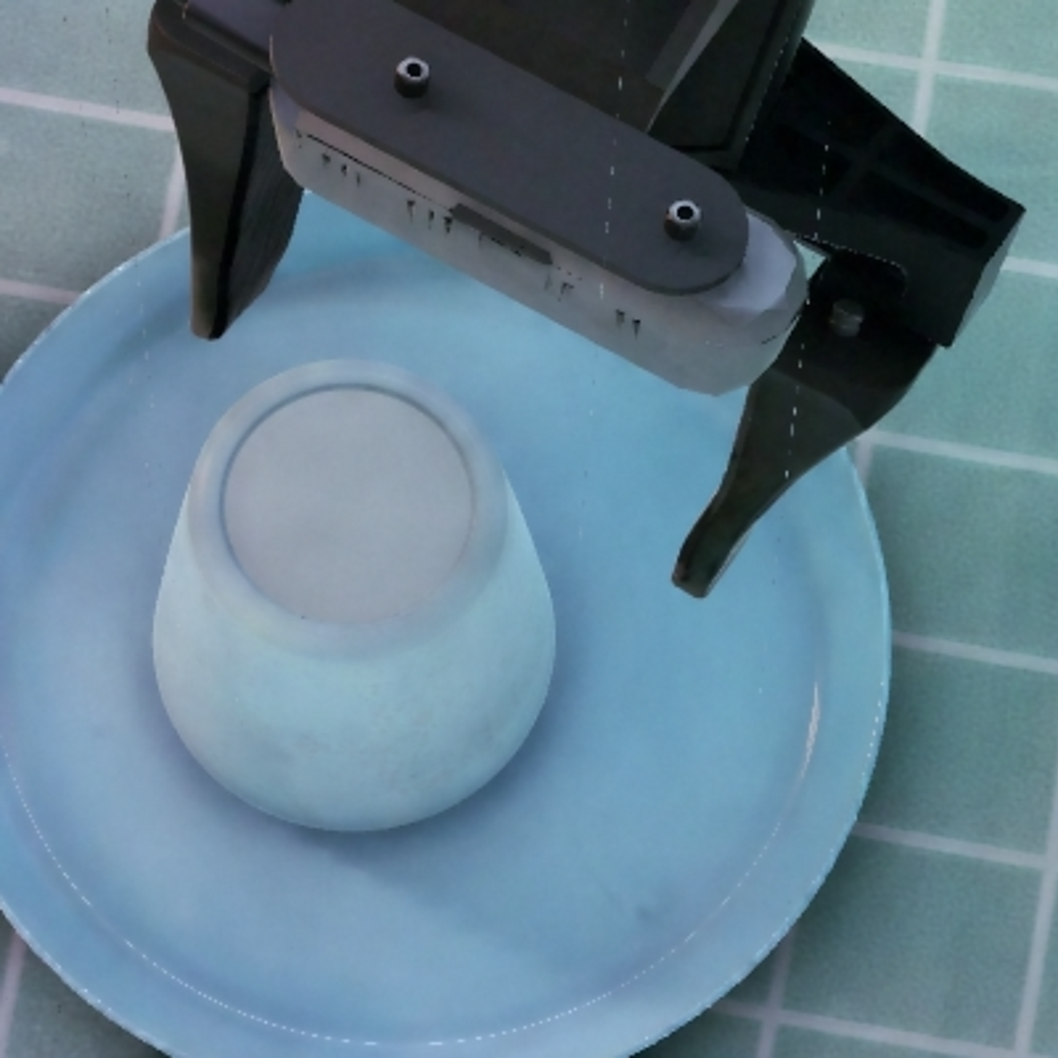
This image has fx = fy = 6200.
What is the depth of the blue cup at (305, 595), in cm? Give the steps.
True span ≈ 7.2 cm
Opposite edges: (158, 595), (549, 595)
Apparent span = 549 - 158 = 391 px
Depth = focal length · true span / apparent span = 6200 · 7.2 / 391 = 114.2 cm
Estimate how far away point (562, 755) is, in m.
1.169
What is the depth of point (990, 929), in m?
1.169
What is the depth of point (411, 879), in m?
1.160
